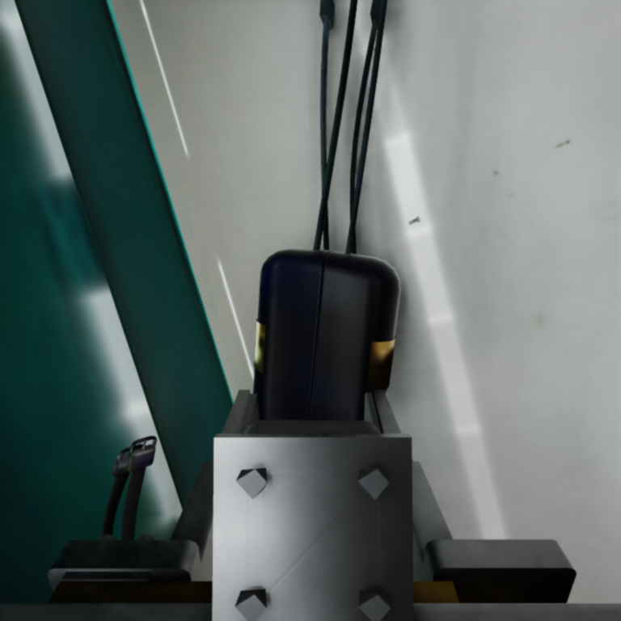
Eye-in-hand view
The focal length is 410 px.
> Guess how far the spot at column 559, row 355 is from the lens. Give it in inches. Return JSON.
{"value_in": 7.9}
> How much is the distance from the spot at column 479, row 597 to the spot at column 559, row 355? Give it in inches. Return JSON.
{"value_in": 6.0}
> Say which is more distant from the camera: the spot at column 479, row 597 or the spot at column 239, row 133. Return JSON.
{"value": "spot at column 239, row 133"}
